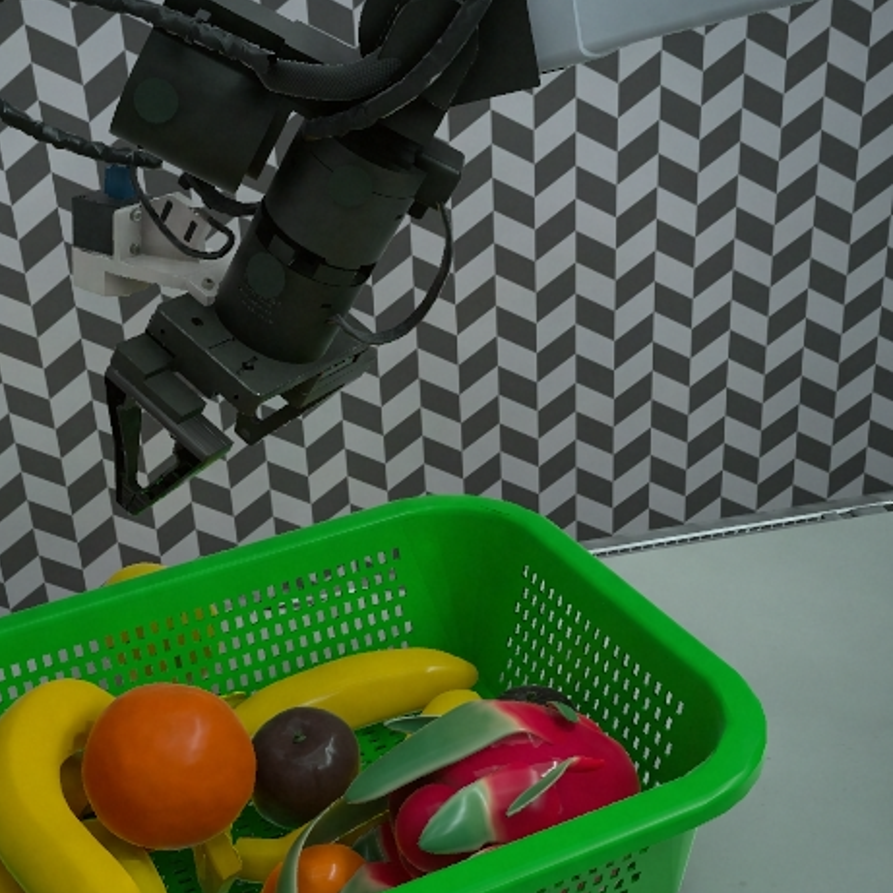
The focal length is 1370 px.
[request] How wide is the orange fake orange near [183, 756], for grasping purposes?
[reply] approximately 7.4 cm
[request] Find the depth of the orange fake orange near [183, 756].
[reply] approximately 56.6 cm
